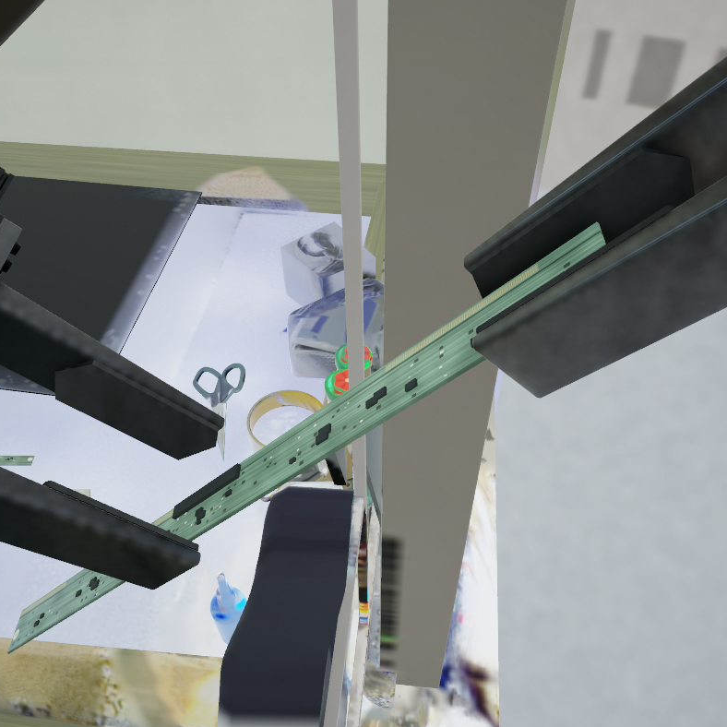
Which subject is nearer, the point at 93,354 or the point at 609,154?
the point at 609,154

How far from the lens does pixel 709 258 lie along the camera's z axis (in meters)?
0.144

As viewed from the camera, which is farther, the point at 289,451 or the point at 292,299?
the point at 292,299

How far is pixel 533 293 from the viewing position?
0.162 m

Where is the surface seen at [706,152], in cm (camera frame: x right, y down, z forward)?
(7.5, -4.6, 16.2)

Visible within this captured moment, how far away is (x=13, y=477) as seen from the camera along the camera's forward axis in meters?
0.191

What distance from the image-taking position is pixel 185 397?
24.8 cm

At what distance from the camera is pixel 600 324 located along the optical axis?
0.159 m

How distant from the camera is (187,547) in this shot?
0.720 feet

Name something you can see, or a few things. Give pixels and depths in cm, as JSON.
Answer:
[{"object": "green handled scissors", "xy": [217, 399], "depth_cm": 81.7}, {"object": "green circuit board strip", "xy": [385, 399], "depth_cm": 20.2}, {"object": "yellow lined tape roll", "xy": [268, 404], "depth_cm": 81.1}]

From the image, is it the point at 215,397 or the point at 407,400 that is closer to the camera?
the point at 407,400

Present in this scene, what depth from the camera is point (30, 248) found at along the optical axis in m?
1.011

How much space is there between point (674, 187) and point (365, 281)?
2.376 ft

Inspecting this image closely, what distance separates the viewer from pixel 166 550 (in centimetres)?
21.4

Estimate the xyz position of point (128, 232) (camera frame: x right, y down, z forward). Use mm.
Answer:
(-330, -183, 1032)

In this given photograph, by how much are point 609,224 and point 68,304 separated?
87.6 cm

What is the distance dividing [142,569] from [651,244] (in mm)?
168

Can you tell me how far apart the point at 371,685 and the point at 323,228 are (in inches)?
21.10
